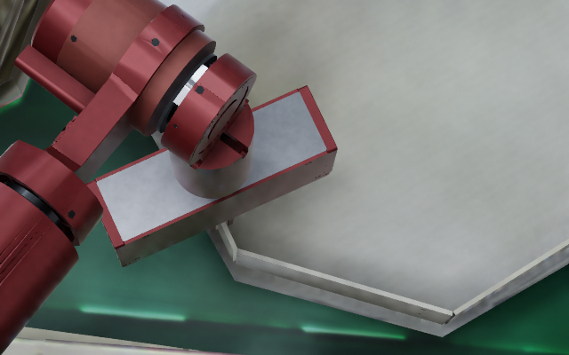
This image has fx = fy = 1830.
<question>Let me know the depth of the spot at (515, 193). Report lengths in centimeters.</question>
<answer>124.1 cm</answer>
<question>Depth estimate for the spot at (434, 9), please. Report lengths in centimeters.</question>
<answer>126.2 cm</answer>
<question>Distance of the spot at (251, 187) from the lens? Report lengths in centimeters.</question>
<answer>105.6 cm</answer>
<question>I'd like the distance from the camera to the spot at (182, 128). Report lengths in centimeters.</question>
<answer>89.5 cm</answer>
